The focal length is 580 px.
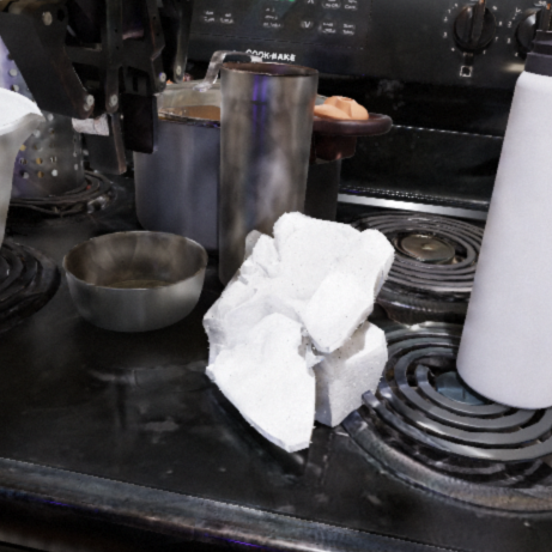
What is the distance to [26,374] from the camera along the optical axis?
392 millimetres

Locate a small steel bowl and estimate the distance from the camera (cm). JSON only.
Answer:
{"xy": [133, 273], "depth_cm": 52.1}

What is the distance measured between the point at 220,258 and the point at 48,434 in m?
0.21

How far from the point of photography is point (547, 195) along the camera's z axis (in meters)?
0.31

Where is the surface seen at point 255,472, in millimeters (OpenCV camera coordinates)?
(-11, 108, 325)

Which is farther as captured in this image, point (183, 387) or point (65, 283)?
point (65, 283)

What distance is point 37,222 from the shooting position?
0.62 m

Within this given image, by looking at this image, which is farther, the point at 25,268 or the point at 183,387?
the point at 25,268

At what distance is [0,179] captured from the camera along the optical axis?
434 mm

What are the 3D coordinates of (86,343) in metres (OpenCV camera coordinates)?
(-0.137, 0.049, 0.429)

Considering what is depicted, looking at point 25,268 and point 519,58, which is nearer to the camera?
point 25,268

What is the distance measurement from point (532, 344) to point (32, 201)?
0.52m

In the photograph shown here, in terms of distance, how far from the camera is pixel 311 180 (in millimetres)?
562

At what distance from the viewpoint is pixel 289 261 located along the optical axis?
38.9cm

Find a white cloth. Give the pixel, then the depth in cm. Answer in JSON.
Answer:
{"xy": [293, 338], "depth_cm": 35.5}

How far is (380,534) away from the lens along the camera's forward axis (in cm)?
29.0

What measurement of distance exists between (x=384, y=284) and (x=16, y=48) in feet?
1.40

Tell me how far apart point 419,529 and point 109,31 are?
298mm

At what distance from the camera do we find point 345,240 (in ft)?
1.34
